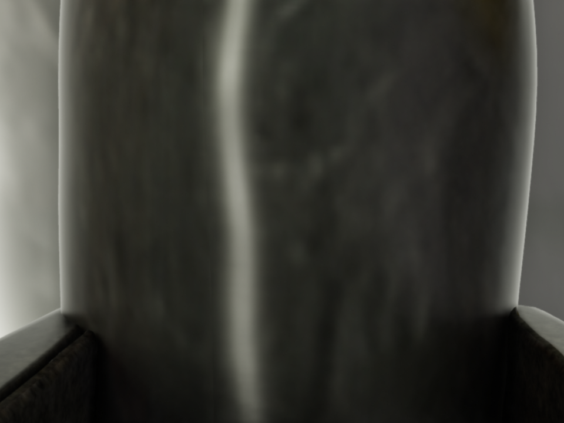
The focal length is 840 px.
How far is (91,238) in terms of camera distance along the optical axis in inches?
2.46

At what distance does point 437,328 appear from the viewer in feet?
0.196

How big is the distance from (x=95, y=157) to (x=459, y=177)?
0.086 feet

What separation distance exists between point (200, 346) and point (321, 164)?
0.050 ft

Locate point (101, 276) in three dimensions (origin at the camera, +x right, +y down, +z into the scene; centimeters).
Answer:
(-1.3, 0.5, 6.2)

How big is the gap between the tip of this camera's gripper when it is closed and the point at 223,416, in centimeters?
1.8

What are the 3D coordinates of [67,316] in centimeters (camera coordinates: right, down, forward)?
(-1.7, 0.8, 6.7)

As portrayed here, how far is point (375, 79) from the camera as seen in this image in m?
0.056

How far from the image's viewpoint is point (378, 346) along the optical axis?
0.191 ft

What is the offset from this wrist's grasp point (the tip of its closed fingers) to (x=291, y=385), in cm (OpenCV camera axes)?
(0.0, -0.3, -1.8)

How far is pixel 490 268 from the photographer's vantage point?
0.206ft

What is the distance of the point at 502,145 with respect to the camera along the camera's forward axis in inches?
2.45

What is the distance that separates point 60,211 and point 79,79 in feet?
0.037

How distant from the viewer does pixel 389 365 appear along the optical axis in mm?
59

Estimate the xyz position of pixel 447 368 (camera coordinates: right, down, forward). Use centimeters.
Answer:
(1.2, 1.1, 6.0)

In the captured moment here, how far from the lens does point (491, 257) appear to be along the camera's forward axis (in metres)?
0.063

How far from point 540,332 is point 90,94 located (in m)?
0.037

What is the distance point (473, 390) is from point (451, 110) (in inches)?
0.82

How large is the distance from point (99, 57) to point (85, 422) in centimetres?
2.6

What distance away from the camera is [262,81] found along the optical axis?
0.055 meters
